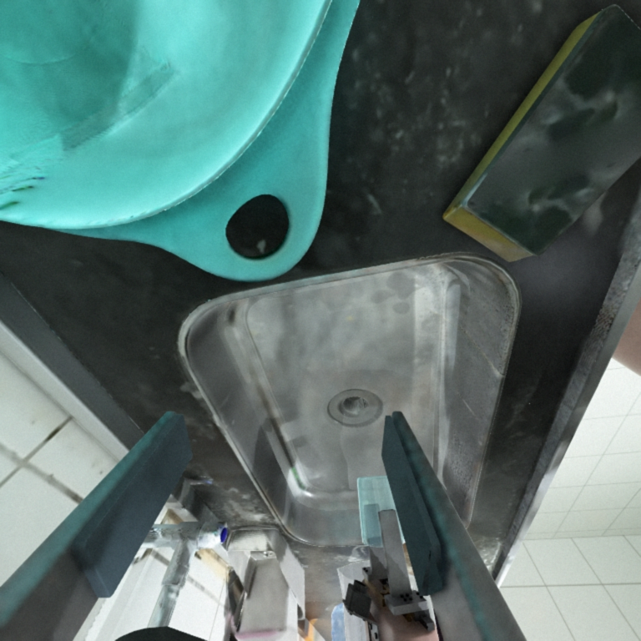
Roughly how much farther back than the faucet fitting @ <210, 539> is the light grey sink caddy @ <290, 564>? about 0.184 m
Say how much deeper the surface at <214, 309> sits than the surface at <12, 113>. about 0.167 m
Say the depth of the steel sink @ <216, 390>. about 0.303 m
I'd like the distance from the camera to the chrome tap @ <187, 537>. about 0.306 m
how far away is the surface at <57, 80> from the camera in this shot about 0.130 m
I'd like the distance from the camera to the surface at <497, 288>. about 0.230 m
